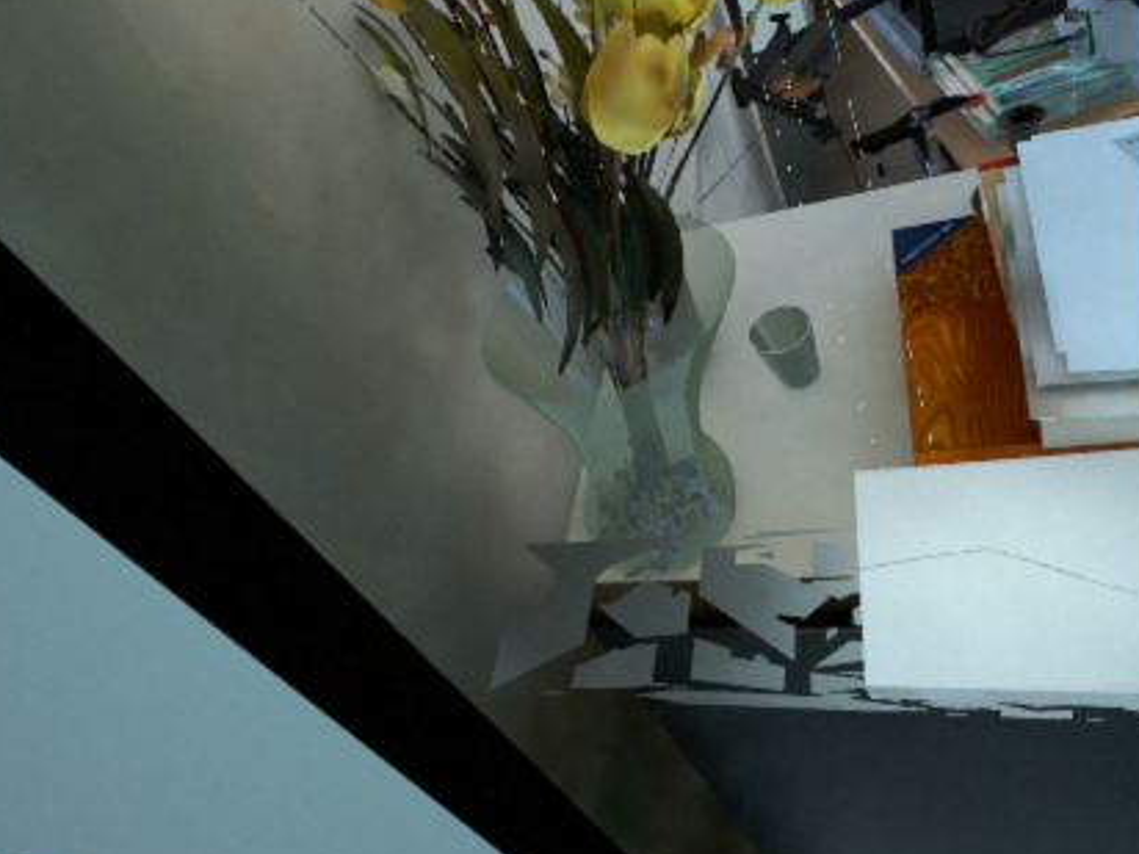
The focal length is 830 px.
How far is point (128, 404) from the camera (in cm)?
39.3
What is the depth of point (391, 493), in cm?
52.1
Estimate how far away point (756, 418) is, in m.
0.736
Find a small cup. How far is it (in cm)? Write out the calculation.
Pixel: (783, 330)
Opposite edges: (765, 312), (818, 375)
Apparent size = sqrt((818 - 765)**2 + (375 - 312)**2) = 82 px
Physical size ~ 7.1 cm
Depth = focal length * physical size / apparent size = 830 * 7.1 / 82 = 71.9 cm
